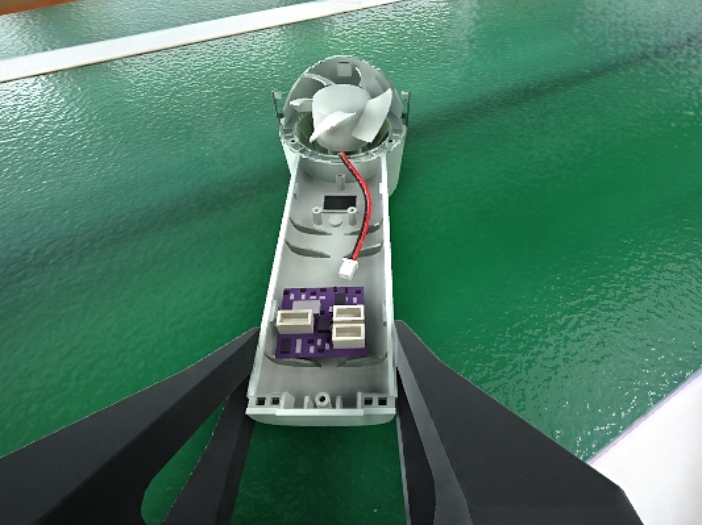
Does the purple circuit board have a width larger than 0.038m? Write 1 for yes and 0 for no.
0
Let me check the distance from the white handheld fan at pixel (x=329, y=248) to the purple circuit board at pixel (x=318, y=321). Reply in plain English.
0.039m or so.
